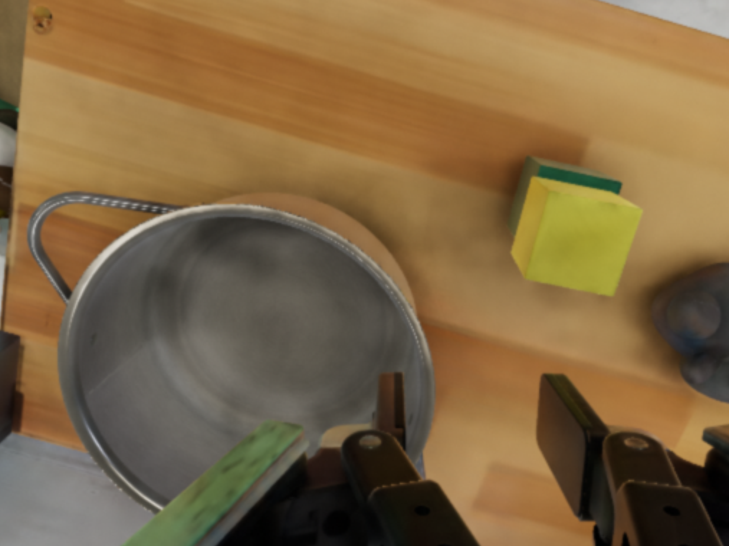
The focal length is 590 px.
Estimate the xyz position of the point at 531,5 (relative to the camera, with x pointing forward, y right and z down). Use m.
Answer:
(0.215, 0.061, -0.098)

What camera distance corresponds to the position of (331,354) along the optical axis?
0.263 metres

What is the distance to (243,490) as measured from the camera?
0.097 metres

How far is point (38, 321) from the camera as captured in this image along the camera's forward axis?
272mm

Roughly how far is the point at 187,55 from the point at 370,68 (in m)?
0.071

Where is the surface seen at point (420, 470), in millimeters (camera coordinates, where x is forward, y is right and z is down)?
(217, 21, 72)

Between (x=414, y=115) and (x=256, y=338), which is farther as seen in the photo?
(x=256, y=338)

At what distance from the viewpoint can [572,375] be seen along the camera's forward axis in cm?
25.8

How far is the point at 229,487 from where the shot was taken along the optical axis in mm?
97

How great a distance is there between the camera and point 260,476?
102mm

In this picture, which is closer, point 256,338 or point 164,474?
point 164,474

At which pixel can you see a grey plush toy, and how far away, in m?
[723, 329], 0.215 m

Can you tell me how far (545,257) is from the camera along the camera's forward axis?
0.182 m

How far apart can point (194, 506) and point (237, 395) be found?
7.28 inches

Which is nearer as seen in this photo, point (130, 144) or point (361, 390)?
point (130, 144)

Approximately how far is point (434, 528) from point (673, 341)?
0.589ft

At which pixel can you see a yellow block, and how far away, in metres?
(580,252), 0.181 metres

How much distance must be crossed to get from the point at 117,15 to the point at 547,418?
0.210 meters

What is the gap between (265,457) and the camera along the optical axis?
0.106 meters
